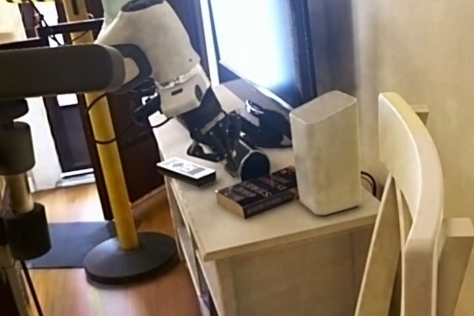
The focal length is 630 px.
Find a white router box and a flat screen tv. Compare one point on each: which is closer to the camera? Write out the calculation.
White router box: pixel (314, 146), depth ≈ 113.2 cm
Flat screen tv: pixel (280, 34), depth ≈ 139.9 cm
Depths: 113.2 < 139.9
Closer: white router box
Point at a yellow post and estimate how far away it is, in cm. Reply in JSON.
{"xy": [135, 258], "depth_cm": 233.0}
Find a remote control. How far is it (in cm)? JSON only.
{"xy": [207, 177], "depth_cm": 138.9}
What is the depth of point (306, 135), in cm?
113.5
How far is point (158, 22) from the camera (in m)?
1.020
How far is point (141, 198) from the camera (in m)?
2.808
